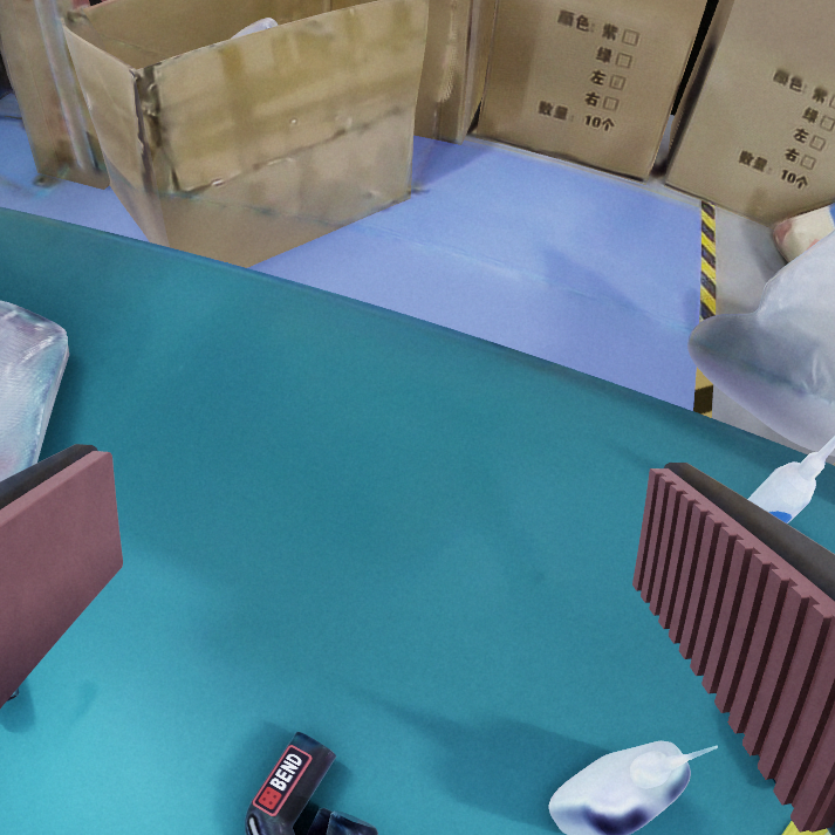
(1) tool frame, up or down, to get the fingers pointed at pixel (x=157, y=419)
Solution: down
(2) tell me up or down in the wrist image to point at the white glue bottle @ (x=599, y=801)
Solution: down
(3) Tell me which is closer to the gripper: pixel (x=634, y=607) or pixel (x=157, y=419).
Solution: pixel (x=634, y=607)
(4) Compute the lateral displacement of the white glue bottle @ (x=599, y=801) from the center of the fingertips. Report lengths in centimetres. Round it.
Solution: right 9 centimeters
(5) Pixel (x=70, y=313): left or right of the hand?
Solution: left
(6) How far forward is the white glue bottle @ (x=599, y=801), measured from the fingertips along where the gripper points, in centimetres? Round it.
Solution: 9 centimeters
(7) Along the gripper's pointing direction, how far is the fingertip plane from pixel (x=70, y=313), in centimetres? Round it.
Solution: 36 centimeters
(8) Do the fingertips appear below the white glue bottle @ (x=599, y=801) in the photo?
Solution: no
